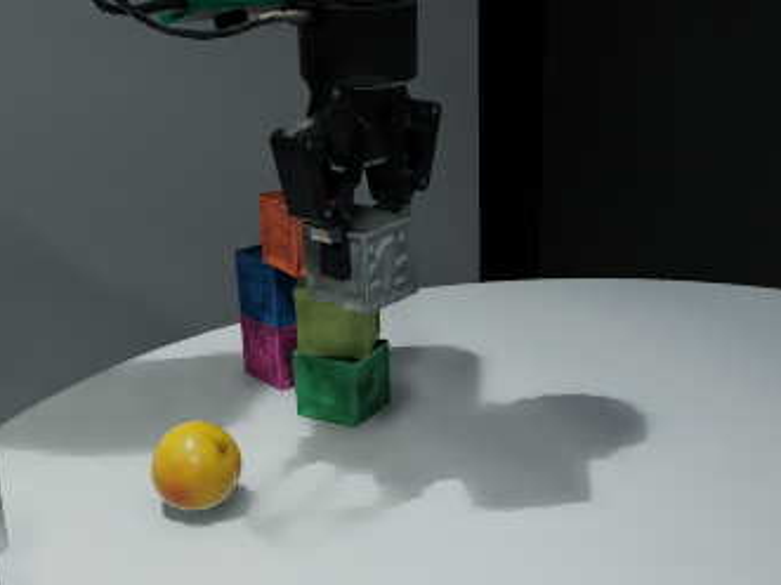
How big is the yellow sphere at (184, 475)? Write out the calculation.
Actual size ≈ 6.0 cm
Edge pixels: (162, 498), (227, 434)
Size in the image = √((227 - 162)² + (498 - 434)²) = 91 px
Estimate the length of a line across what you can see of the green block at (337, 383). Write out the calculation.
Actual size ≈ 7.4 cm
Edge pixels: (295, 387), (388, 380)
Size in the image = √((388 - 295)² + (387 - 380)²) = 93 px
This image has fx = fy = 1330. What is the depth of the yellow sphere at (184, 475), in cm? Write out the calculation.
Depth = focal length × actual size / size in the image = 1330 × 6.0 / 91 = 87.7 cm
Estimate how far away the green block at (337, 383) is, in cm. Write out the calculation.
Depth = focal length × actual size / size in the image = 1330 × 7.4 / 93 = 105.8 cm
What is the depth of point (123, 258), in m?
2.030
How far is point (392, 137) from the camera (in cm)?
85.0
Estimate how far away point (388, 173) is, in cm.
87.0
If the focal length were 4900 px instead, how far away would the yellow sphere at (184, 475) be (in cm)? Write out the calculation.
Depth = focal length × actual size / size in the image = 4900 × 6.0 / 91 = 323.1 cm
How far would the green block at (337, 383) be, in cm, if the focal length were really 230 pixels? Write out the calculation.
Depth = focal length × actual size / size in the image = 230 × 7.4 / 93 = 18.3 cm
